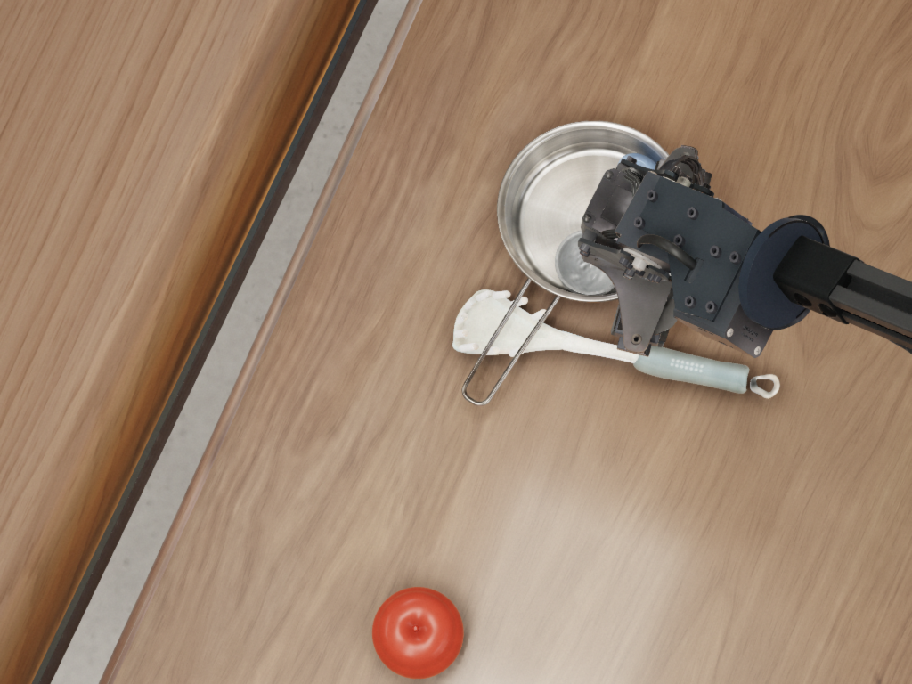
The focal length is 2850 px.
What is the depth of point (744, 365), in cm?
145.7
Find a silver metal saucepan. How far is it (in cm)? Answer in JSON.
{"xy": [530, 183], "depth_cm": 149.3}
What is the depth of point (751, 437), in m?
1.457
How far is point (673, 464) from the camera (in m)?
1.456
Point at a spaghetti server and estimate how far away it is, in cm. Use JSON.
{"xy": [733, 374], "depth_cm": 145.4}
